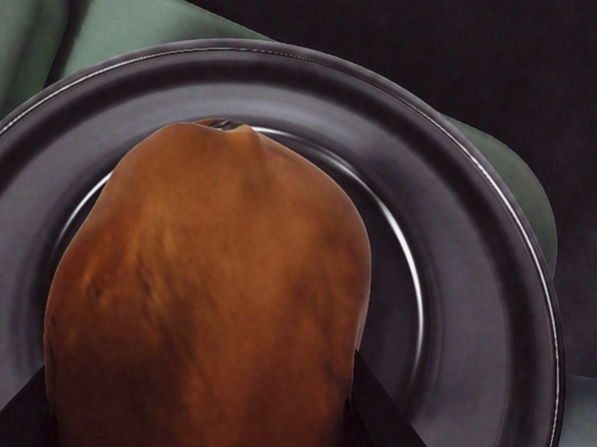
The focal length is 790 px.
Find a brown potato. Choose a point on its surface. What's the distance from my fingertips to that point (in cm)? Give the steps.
Where the fingertips would meet: at (211, 361), depth ≈ 15.0 cm
Brown potato: at (167, 319), depth ≈ 12.0 cm
Forward = object depth - fingertip depth = 12.0 - 15.0 = -3.0 cm
Right of the fingertips ≈ -0.5 cm
Down from the fingertips ≈ -1.0 cm
Distance = √(forward² + right² + down²) = √((-3.0)² + (-0.5)² + (-1.0)²) = 3.2 cm
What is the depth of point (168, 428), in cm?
12.5
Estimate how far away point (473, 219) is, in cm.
19.7
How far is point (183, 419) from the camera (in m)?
0.125
